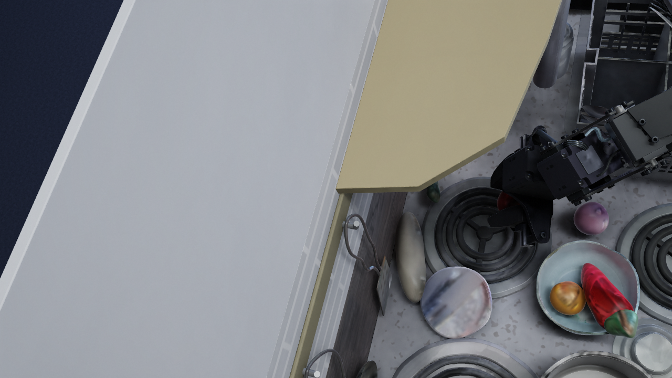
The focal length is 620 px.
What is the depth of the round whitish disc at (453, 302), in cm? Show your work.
Real size ≈ 7.1 cm
Opposite edges: (422, 313), (490, 290)
Size in pixels = √((490 − 422)² + (313 − 290)²) = 72 px
Distance from the camera = focal length × real size / size in pixels = 620 × 7.1 / 72 = 61.1 cm
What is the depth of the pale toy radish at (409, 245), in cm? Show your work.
Real size ≈ 9.5 cm
Opposite edges: (406, 212), (414, 302)
Size in pixels = √((414 − 406)² + (302 − 212)²) = 90 px
Distance from the camera = focal length × real size / size in pixels = 620 × 9.5 / 90 = 65.4 cm
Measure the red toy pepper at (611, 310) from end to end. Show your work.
Real size ≈ 7.5 cm
Opposite edges: (580, 276), (634, 335)
Size in pixels = √((634 − 580)² + (335 − 276)²) = 80 px
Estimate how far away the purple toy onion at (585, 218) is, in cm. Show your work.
Real size ≈ 3.2 cm
Opposite edges: (573, 218), (608, 218)
Size in pixels = 608 − 573 = 35 px
Distance from the camera = focal length × real size / size in pixels = 620 × 3.2 / 35 = 56.7 cm
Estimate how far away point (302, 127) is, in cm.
36.4
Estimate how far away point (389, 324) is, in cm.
63.3
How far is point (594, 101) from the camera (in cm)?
63.4
